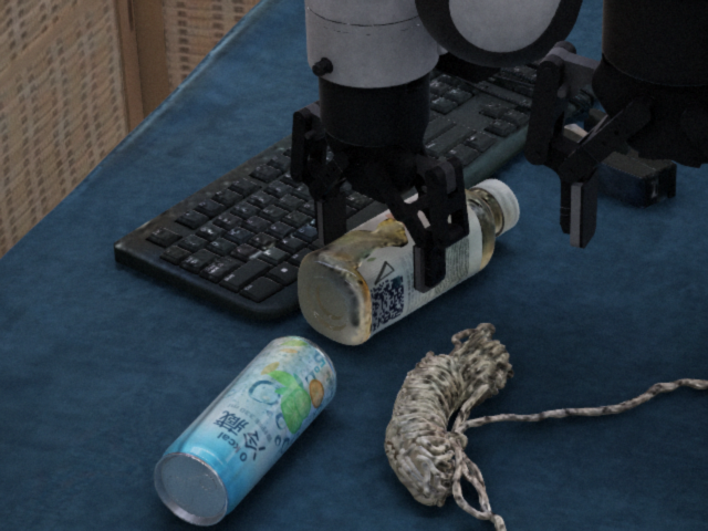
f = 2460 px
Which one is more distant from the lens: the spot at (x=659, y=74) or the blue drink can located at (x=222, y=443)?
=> I'd go with the blue drink can located at (x=222, y=443).
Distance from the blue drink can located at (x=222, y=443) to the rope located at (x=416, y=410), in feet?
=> Roughly 0.4 feet in a straight line.
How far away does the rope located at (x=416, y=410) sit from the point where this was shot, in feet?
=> That's 5.2 feet.
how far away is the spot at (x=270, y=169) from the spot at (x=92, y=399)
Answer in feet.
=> Approximately 1.0 feet.
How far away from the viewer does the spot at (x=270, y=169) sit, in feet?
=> Looks like 6.2 feet.
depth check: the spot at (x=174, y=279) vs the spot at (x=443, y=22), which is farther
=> The spot at (x=174, y=279) sits farther back.
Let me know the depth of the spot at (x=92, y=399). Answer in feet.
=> Somewhere near 5.5 feet.
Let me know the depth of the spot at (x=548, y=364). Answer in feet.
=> Its depth is about 5.5 feet.
